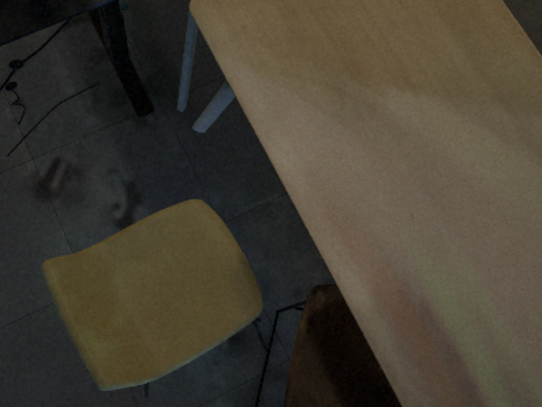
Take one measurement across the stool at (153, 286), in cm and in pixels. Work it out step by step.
Physical size: about 44.1 cm
Endpoints: (127, 226), (186, 363)
Size in pixels = sqrt((186 - 127)^2 + (363 - 226)^2) = 149 px
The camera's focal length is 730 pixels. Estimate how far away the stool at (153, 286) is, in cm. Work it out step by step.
Depth = focal length * physical size / size in pixels = 730 * 44.1 / 149 = 216.1 cm
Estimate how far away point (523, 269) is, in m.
2.001
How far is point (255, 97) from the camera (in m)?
2.166
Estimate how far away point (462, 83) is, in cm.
219.6
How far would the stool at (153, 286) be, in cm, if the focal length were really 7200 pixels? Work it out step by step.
Depth = focal length * physical size / size in pixels = 7200 * 44.1 / 149 = 2131.0 cm
